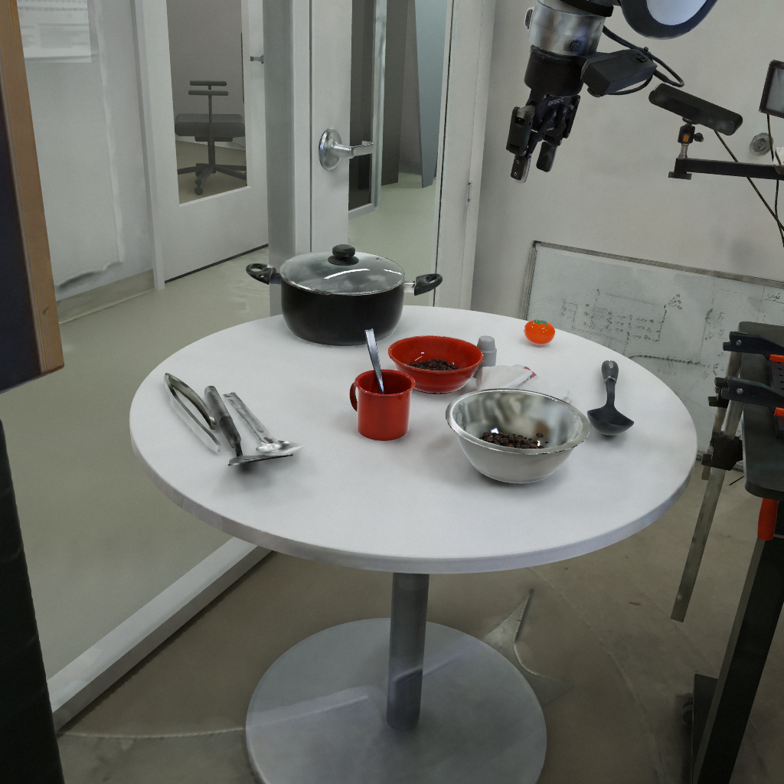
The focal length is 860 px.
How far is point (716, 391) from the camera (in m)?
1.352
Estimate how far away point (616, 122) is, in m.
2.615
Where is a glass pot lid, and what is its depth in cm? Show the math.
Location: (386, 273)
Edges: (279, 269), (403, 269)
Size in pixels = 403 − 279 = 124 px
True size ≈ 24.1 cm
Distance = focal length × true size / size in pixels = 860 × 24.1 / 124 = 167.1 cm
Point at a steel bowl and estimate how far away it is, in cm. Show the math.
Location: (517, 418)
Edges: (457, 435), (587, 435)
Size in pixels = 587 − 457 = 130 px
True size ≈ 17.8 cm
Distance = focal length × true size / size in pixels = 860 × 17.8 / 130 = 117.8 cm
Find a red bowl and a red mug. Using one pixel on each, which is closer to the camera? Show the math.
Red bowl: pixel (468, 351), depth ≈ 151.1 cm
Red mug: pixel (377, 418), depth ≈ 127.4 cm
Comparison: 127.4 < 151.1
Closer: red mug
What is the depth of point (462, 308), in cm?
301.6
